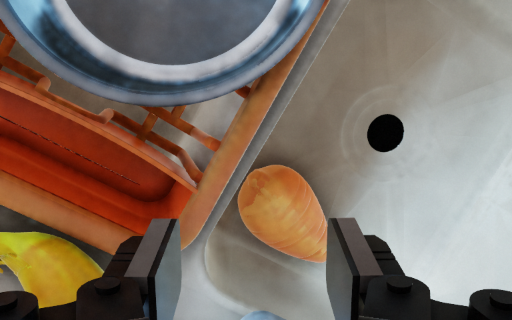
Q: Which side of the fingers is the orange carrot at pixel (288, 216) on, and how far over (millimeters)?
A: right 15 mm
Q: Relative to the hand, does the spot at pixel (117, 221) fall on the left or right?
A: left
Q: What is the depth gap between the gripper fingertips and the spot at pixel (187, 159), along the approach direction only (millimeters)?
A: 57 mm
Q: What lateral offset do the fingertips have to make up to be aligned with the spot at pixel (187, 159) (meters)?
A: left 0.024 m
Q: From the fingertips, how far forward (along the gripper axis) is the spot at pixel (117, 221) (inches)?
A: 1.4 in
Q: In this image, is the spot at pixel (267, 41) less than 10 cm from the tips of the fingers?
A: yes
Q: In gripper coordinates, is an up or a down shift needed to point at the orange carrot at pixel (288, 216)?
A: down
